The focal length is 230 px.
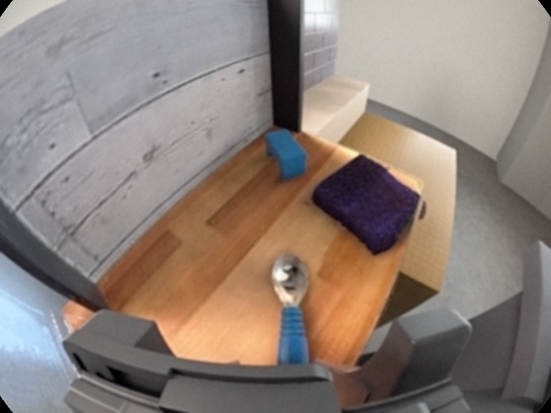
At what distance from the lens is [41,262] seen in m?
0.102

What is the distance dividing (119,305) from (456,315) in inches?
9.82

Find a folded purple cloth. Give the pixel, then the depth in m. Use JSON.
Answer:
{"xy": [371, 196], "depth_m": 0.239}

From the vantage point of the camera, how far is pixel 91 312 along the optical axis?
0.545 feet

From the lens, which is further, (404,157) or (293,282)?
(404,157)

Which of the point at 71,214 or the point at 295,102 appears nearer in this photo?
the point at 71,214

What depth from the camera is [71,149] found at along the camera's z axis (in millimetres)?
125

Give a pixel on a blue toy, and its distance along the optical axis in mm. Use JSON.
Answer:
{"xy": [288, 163], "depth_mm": 255}

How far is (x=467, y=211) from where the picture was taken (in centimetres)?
112.8

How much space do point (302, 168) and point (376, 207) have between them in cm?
9.7

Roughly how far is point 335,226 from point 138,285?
20.8cm

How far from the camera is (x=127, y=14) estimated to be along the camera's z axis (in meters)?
0.106

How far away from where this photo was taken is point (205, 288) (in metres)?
0.191

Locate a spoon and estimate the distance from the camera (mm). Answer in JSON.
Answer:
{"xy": [285, 280], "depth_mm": 192}

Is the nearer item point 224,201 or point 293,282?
point 293,282

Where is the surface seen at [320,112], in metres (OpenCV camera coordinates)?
(0.123, -0.257, 0.590)

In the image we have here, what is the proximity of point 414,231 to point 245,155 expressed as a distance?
1.423 feet

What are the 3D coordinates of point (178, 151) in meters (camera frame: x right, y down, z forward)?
(-0.103, -0.058, 0.225)

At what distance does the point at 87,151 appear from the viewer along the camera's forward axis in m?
0.138

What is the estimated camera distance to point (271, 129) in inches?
13.73
